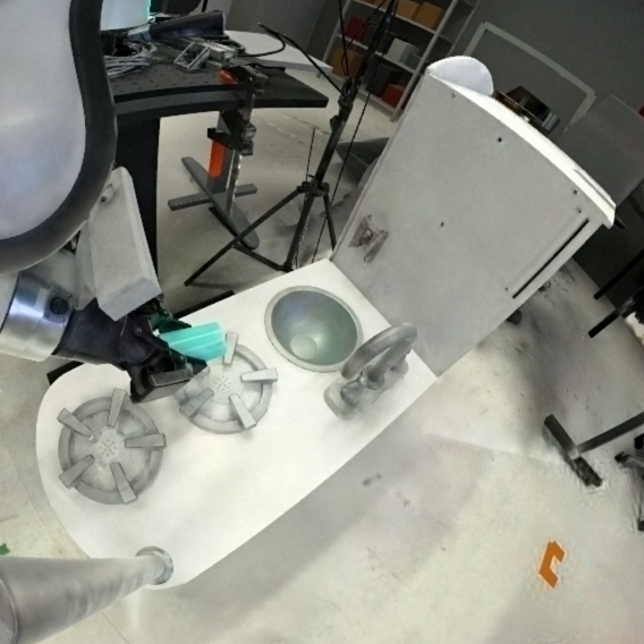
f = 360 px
1. Range to the faucet spout at pixel x=382, y=341? Answer in a sentence.
The faucet spout at pixel x=382, y=341 lies at roughly 0.378 m from the camera.
2. Which one is closer up, the toy sink bowl at pixel x=314, y=314 or pixel x=73, y=145? Answer in a sentence.
Of pixel x=73, y=145 and the toy sink bowl at pixel x=314, y=314, the one nearer the lens is pixel x=73, y=145.
3. How far is the faucet spout at pixel x=382, y=341 from the toy sink bowl at pixel x=314, y=314? Answer in a sentence.
Measured point to point, the faucet spout at pixel x=382, y=341 and the toy sink bowl at pixel x=314, y=314 are 0.266 m apart.
4. Estimate depth: pixel x=36, y=289. Tell me briefly.
Pixel x=36, y=289 appears at a camera distance of 0.175 m.
5. What's the range from the camera to pixel x=263, y=445? Answer in a sentence.
From where the picture was taken, pixel x=263, y=445 is about 0.426 m away.
6. What depth does the camera see pixel x=147, y=533 at? Tell me briefly.
In camera coordinates, pixel x=147, y=533 has a depth of 0.314 m.
7. Let me know the depth of pixel x=505, y=202. Tell me briefly.
From the lens, pixel x=505, y=202 is about 0.391 m away.
